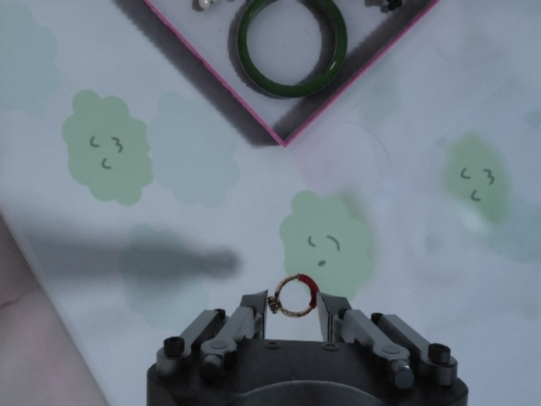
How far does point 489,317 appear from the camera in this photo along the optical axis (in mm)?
298

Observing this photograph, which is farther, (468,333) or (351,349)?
(468,333)

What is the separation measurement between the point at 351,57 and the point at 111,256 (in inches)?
9.03

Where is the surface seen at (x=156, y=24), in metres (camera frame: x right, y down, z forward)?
(-0.082, -0.128, 0.286)

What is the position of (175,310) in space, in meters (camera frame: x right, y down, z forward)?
(-0.073, 0.082, 0.304)

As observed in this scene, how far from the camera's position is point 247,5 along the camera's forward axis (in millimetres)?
271

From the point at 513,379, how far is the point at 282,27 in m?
0.312

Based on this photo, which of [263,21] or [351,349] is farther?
[263,21]

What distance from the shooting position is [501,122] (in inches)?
11.25

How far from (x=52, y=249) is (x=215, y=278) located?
12.5 cm

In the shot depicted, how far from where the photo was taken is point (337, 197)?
0.963 feet

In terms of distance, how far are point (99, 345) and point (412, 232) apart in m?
0.253

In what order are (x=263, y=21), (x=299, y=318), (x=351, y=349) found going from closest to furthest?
(x=351, y=349) → (x=263, y=21) → (x=299, y=318)

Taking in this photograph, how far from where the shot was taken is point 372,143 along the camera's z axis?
289mm

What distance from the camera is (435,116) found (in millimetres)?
287

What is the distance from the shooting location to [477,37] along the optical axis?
281mm

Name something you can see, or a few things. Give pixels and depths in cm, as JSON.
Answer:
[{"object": "green jade bangle", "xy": [283, 91], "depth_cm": 27.3}]

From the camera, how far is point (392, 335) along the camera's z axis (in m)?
0.139
